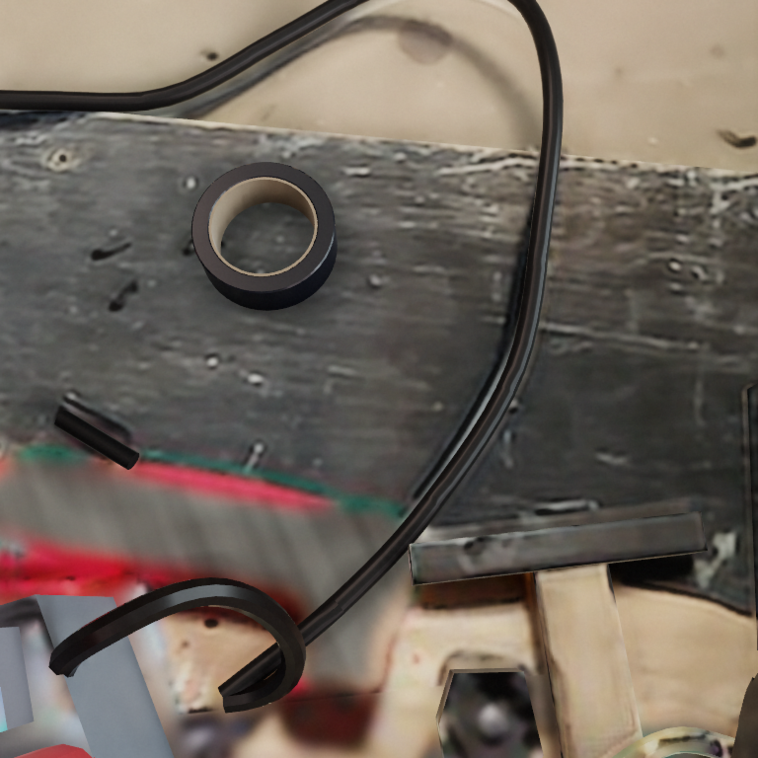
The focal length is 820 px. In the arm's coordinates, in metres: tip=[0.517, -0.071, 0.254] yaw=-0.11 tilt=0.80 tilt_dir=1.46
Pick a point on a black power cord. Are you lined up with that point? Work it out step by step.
Black power cord: pixel (368, 574)
Where the gripper would land if it went straight down: (367, 621)
Gap right in the picture ≈ 0.000 m
Gap up in the picture ≈ 0.014 m
Picture right, in the arm's axes = (cos(yaw), sin(yaw)) = (cos(-0.11), sin(-0.11)) = (0.994, -0.110)
Picture up, in the arm's axes = (-sin(yaw), cos(yaw)) = (0.110, 0.994)
Move = gap right × picture right + gap up × picture up = 0.000 × (0.994, -0.110) + 0.014 × (0.110, 0.994) = (0.002, 0.014) m
Target = tip + move = (0.517, -0.071) + (0.002, 0.014) = (0.519, -0.057) m
Distance to move = √(0.002² + 0.014²) = 0.014 m
Lined up (within 0.02 m)? 0.014 < 0.02, so yes
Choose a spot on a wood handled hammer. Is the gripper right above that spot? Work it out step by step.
Wood handled hammer: pixel (603, 720)
Where the gripper would land if it went straight down: (367, 621)
Gap right in the picture ≈ 0.067 m
Gap up in the picture ≈ -0.027 m
Picture right, in the arm's axes = (cos(yaw), sin(yaw)) = (cos(-0.11), sin(-0.11)) = (0.994, -0.110)
Picture up, in the arm's axes = (-sin(yaw), cos(yaw)) = (0.110, 0.994)
Move = gap right × picture right + gap up × picture up = 0.067 × (0.994, -0.110) + (-0.027) × (0.110, 0.994) = (0.064, -0.034) m
Target = tip + move = (0.517, -0.071) + (0.064, -0.034) = (0.581, -0.105) m
Distance to move = √(0.064² + (-0.034)²) = 0.072 m
Lined up (within 0.02 m)? 0.072 ≥ 0.02, so no
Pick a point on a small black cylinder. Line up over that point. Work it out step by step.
Small black cylinder: pixel (80, 426)
Where the gripper would land if it went straight down: (367, 621)
Gap right in the picture ≈ -0.093 m
Gap up in the picture ≈ 0.060 m
Picture right, in the arm's axes = (cos(yaw), sin(yaw)) = (cos(-0.11), sin(-0.11)) = (0.994, -0.110)
Picture up, in the arm's axes = (-sin(yaw), cos(yaw)) = (0.110, 0.994)
Move = gap right × picture right + gap up × picture up = -0.093 × (0.994, -0.110) + 0.060 × (0.110, 0.994) = (-0.086, 0.070) m
Target = tip + move = (0.517, -0.071) + (-0.086, 0.070) = (0.431, -0.001) m
Distance to move = √((-0.086)² + 0.070²) = 0.111 m
Lined up before the move (within 0.02 m)? 0.111 ≥ 0.02, so no
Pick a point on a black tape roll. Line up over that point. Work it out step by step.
Black tape roll: pixel (243, 190)
Where the gripper would land if it went straight down: (367, 621)
Gap right in the picture ≈ -0.043 m
Gap up in the picture ≈ 0.142 m
Picture right, in the arm's axes = (cos(yaw), sin(yaw)) = (cos(-0.11), sin(-0.11)) = (0.994, -0.110)
Picture up, in the arm's axes = (-sin(yaw), cos(yaw)) = (0.110, 0.994)
Move = gap right × picture right + gap up × picture up = -0.043 × (0.994, -0.110) + 0.142 × (0.110, 0.994) = (-0.027, 0.146) m
Target = tip + move = (0.517, -0.071) + (-0.027, 0.146) = (0.490, 0.075) m
Distance to move = √((-0.027)² + 0.146²) = 0.148 m
Lined up before the move (within 0.02 m)? 0.148 ≥ 0.02, so no
